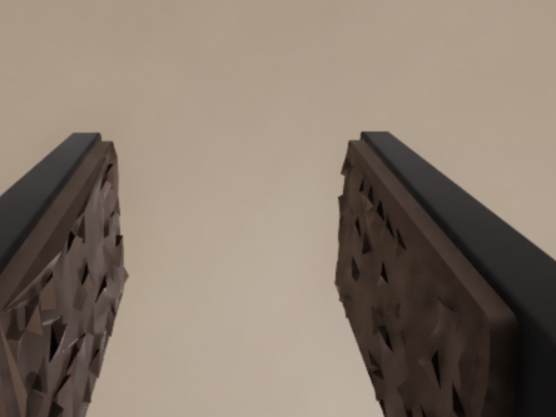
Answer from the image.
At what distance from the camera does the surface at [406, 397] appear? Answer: Roughly 55 mm from the viewpoint.
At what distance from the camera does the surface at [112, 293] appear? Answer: Roughly 75 mm from the viewpoint.
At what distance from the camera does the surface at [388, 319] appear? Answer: Roughly 62 mm from the viewpoint.
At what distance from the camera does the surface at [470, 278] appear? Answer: Roughly 45 mm from the viewpoint.
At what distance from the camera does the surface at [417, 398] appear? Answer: Roughly 53 mm from the viewpoint.
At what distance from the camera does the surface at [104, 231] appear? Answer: Roughly 69 mm from the viewpoint.
